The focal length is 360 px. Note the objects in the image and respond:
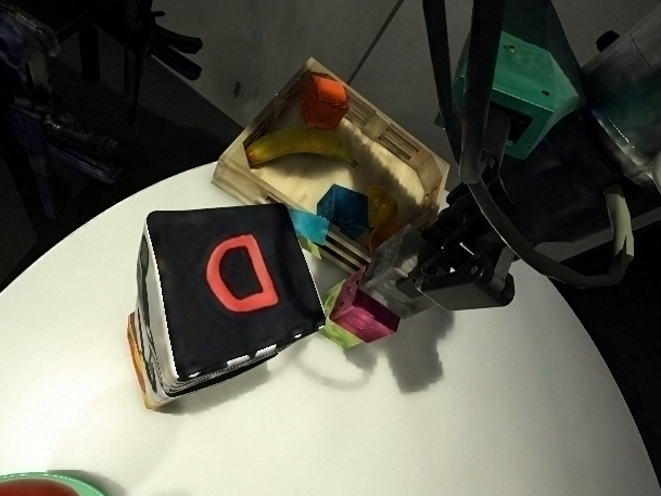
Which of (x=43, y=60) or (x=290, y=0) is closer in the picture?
(x=43, y=60)

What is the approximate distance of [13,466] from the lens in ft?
0.908

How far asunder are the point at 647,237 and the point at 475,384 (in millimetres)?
993

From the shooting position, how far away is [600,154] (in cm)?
16.8

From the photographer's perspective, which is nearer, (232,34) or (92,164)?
(92,164)

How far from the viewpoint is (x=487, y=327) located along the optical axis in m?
0.585

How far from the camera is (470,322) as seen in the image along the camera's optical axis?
1.872 feet

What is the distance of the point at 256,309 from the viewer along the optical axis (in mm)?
172

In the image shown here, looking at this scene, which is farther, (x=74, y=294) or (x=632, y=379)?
(x=632, y=379)

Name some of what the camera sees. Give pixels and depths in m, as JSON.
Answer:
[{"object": "red toy cube", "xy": [325, 105], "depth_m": 0.555}, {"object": "yellow toy banana", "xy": [290, 142], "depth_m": 0.506}]

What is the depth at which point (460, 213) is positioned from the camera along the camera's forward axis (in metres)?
0.278

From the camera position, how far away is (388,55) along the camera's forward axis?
1.052 metres

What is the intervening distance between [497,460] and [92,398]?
0.491 m

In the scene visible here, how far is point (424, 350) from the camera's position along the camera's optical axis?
50.5cm

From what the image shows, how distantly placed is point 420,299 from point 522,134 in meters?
0.199

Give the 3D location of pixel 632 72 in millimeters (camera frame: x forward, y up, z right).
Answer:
(147, 72, 125)

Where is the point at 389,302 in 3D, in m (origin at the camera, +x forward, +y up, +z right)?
(0.328, -0.050, 0.054)

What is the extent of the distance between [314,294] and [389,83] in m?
1.075
